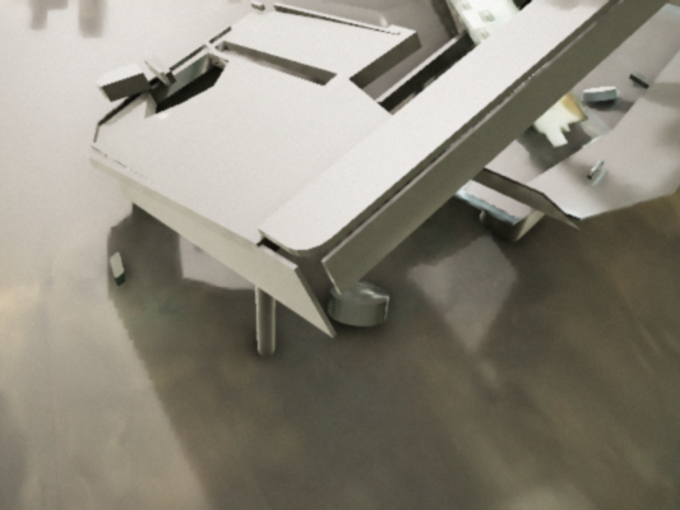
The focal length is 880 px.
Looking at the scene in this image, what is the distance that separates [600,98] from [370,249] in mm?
238

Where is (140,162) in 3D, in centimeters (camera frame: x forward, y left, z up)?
(46.8, 10.6, 4.9)

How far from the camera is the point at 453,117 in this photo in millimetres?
376

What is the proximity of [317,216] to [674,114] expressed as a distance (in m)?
0.246

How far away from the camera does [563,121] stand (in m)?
0.494

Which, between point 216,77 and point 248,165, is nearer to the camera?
point 248,165

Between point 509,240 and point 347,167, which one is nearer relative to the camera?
point 347,167

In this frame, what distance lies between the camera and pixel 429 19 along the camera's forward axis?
0.558 m

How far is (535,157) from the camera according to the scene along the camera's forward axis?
504mm

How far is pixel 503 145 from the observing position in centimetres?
38.6

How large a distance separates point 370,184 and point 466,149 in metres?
0.045

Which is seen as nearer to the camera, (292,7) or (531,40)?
(531,40)

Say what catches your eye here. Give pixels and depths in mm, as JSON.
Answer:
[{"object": "short grey cylinder", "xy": [357, 304], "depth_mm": 504}]

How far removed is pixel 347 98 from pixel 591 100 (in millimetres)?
177

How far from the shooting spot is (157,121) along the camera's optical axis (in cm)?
49.8

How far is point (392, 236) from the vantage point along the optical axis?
363 millimetres

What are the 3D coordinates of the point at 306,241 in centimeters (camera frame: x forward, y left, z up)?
(35.1, 1.3, 0.5)

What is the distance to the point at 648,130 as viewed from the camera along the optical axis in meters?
0.485
